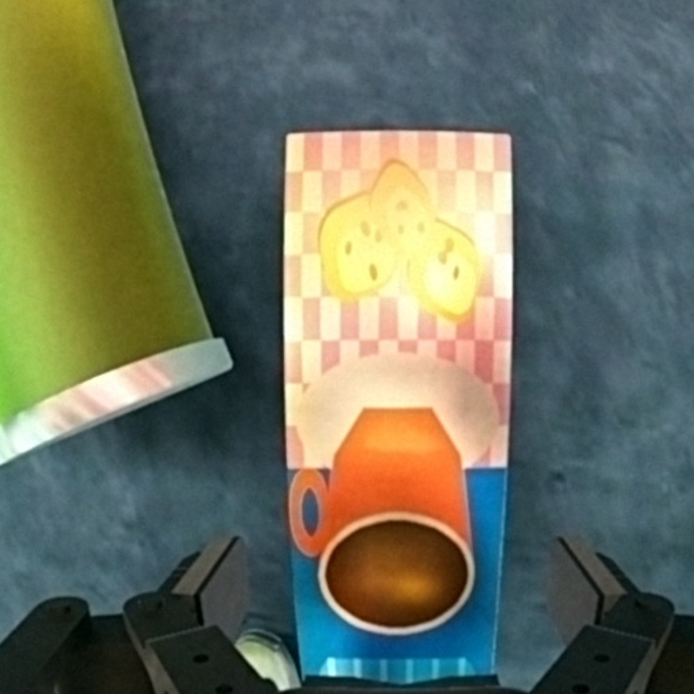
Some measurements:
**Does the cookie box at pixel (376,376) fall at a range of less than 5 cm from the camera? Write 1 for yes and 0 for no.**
0

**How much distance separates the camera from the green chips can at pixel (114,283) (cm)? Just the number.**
12.2

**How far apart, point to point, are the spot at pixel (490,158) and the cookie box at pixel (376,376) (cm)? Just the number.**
5.7

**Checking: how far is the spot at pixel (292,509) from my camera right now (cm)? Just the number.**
13.3

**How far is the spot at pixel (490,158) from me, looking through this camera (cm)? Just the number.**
12.5

